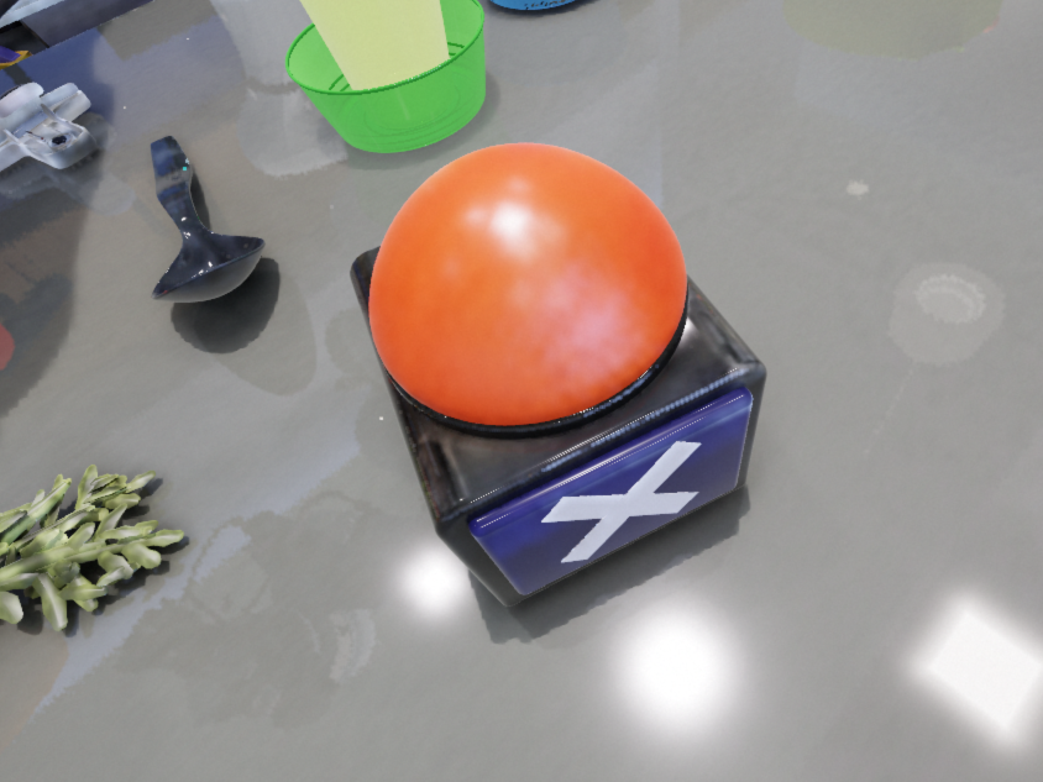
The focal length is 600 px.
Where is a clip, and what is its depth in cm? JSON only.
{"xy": [56, 135], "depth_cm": 40.8}
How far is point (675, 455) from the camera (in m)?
0.161
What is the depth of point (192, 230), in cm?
31.6
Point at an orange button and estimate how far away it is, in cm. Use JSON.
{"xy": [541, 340], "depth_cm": 13.7}
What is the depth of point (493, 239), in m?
0.135
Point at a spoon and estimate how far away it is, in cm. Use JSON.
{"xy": [197, 271], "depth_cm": 31.5}
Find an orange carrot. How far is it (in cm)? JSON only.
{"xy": [46, 554], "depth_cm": 22.1}
